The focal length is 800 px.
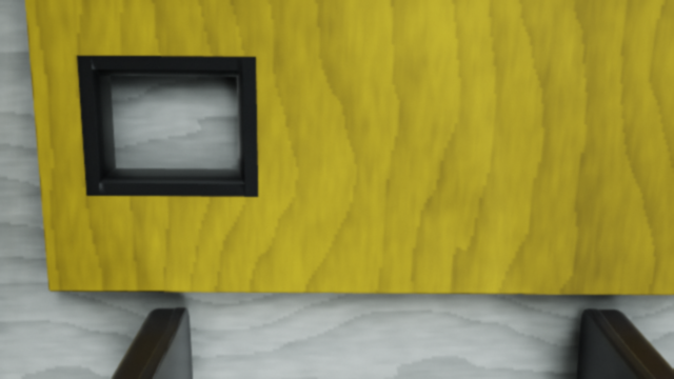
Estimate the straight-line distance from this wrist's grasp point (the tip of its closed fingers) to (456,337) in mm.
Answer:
14

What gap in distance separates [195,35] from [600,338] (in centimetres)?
7.6

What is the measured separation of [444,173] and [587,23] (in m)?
0.03

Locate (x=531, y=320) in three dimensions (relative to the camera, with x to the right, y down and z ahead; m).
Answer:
(0.032, 0.022, 0.133)

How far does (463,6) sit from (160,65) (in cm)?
4.5

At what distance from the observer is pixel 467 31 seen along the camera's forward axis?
0.12 m

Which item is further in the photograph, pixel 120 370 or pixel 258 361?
pixel 258 361

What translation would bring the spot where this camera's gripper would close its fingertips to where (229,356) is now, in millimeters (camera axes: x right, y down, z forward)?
(-27, 0, -6)

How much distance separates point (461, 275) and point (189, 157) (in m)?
0.05

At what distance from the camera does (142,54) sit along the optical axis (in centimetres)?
11.6

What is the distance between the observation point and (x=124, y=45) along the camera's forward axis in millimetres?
116

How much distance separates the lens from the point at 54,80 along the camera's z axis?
0.384 feet

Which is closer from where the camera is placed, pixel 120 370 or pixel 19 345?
pixel 120 370

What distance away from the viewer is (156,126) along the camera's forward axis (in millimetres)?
126

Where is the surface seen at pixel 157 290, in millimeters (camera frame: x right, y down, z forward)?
(-28, 16, 125)

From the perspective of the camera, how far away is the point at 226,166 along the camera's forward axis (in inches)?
5.01

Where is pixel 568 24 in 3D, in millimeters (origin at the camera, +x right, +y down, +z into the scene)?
(33, -24, 115)

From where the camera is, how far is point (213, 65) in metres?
0.12

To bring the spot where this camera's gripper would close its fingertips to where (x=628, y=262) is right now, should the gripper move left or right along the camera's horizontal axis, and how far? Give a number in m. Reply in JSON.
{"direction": "right", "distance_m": 0.037}

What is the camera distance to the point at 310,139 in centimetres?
11.9

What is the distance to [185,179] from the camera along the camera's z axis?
121 millimetres

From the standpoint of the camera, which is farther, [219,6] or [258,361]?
[258,361]

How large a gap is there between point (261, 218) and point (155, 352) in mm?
25

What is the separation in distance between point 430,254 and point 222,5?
0.05 metres
